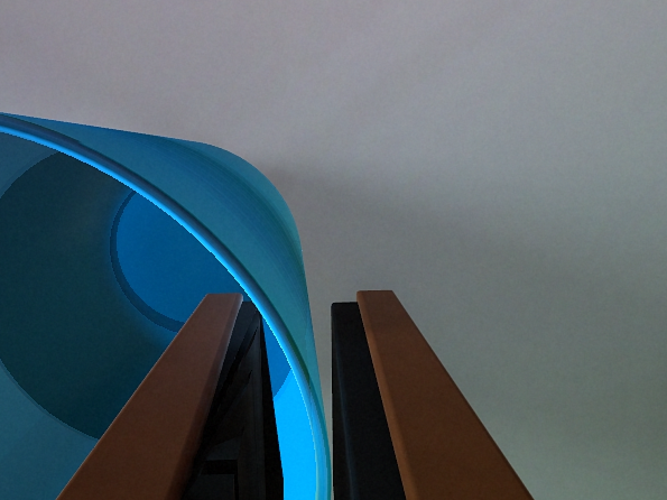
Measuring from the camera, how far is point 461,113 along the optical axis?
12.7 centimetres

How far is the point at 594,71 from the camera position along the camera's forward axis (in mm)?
124

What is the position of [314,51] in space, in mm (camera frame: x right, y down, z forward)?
(-4, -45, 125)

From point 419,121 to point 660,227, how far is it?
6.2cm

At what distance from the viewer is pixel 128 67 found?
0.127 meters

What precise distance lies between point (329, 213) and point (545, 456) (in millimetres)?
88

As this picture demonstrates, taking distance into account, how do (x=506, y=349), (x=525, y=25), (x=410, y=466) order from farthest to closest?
(x=506, y=349)
(x=525, y=25)
(x=410, y=466)

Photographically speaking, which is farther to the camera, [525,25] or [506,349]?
[506,349]

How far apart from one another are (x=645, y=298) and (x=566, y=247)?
0.024 metres

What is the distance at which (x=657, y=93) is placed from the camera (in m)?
0.125

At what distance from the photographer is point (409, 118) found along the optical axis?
0.420ft

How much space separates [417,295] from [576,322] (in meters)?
0.040

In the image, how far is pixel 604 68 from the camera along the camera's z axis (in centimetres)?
12.4

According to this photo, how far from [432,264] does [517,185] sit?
2.7 centimetres

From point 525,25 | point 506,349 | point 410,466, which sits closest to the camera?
point 410,466

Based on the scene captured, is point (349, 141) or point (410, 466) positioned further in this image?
point (349, 141)

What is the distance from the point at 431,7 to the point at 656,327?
9.5 centimetres

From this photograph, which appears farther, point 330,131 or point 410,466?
point 330,131

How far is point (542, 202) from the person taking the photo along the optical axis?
132mm

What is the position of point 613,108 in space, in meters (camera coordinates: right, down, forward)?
(0.062, -0.032, 0.126)

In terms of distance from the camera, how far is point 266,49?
0.125m

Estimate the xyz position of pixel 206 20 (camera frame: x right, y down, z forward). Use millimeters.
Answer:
(-28, -51, 124)

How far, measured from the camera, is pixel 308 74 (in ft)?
0.414
